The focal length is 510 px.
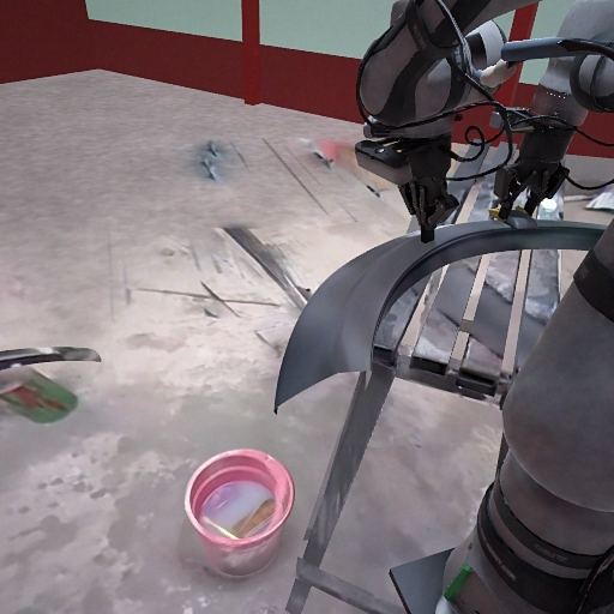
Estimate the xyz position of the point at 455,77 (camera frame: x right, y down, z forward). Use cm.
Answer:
(16.9, -26.2, 58.0)

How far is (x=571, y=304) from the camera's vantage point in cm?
32.2

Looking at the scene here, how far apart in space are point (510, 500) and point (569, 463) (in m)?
0.177

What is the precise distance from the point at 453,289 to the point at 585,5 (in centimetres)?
45.1

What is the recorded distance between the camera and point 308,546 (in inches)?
43.05

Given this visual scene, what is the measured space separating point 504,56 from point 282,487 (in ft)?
4.276

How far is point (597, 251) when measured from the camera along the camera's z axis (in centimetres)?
32.2

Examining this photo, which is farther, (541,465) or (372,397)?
(372,397)

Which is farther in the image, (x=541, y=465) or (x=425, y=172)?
(x=425, y=172)

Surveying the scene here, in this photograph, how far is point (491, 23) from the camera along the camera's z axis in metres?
0.591

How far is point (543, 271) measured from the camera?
928 millimetres

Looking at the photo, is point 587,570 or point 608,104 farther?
point 608,104

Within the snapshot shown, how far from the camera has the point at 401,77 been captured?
548 millimetres

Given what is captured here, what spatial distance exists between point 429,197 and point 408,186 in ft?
0.203

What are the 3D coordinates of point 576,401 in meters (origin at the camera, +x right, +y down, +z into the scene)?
(0.150, 0.053, 0.285)

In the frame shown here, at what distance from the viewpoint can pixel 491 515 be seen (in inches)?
19.00

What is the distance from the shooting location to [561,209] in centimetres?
117.1
